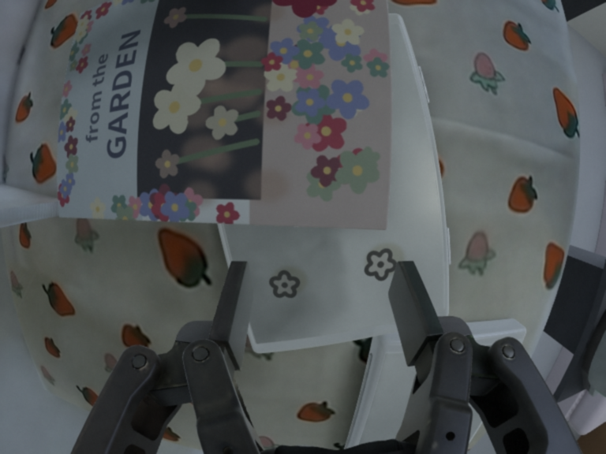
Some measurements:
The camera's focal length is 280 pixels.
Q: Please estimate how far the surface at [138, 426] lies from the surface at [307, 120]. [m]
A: Best guess: 0.124m.
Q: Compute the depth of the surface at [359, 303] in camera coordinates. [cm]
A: About 15.8cm.
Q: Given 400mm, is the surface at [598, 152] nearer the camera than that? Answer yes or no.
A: no
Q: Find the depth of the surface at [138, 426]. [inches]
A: It's about 2.4in away.
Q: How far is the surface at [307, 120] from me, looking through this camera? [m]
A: That's 0.098m.
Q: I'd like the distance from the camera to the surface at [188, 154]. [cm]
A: The depth is 10.2cm.
